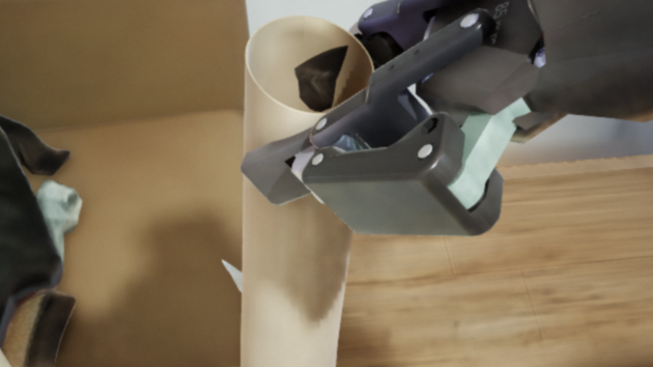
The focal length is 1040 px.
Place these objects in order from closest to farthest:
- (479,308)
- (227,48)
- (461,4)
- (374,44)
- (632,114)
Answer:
(632,114)
(461,4)
(374,44)
(227,48)
(479,308)

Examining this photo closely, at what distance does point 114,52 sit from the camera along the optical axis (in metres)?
1.43

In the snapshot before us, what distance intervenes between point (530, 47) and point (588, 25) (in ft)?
0.07

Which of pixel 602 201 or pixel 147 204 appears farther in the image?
pixel 602 201

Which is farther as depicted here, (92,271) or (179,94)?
(179,94)

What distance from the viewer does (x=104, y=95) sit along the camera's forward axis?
1488mm

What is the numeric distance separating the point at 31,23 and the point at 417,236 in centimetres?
85.3

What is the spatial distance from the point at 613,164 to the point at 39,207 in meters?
1.20

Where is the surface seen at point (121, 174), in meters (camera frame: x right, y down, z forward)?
(-0.277, -0.012, 1.408)

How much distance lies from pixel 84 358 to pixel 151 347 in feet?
0.26

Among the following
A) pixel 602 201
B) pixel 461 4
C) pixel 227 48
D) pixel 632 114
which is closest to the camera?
pixel 632 114

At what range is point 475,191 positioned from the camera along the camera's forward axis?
27.4 centimetres

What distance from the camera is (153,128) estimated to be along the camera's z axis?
1.49m

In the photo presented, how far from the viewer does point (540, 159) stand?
2038 mm

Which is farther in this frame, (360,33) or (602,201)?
(602,201)

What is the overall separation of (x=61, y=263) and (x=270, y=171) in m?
0.99

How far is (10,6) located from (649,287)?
3.953 ft

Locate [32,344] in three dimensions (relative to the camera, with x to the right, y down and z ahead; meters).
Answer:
(-0.350, 0.192, 1.240)

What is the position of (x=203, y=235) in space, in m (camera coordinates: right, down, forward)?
(-0.160, 0.068, 1.359)

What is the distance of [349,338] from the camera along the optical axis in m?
1.80

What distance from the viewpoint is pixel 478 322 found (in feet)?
6.00

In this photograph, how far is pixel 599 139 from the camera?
2014mm

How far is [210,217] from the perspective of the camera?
1380 mm
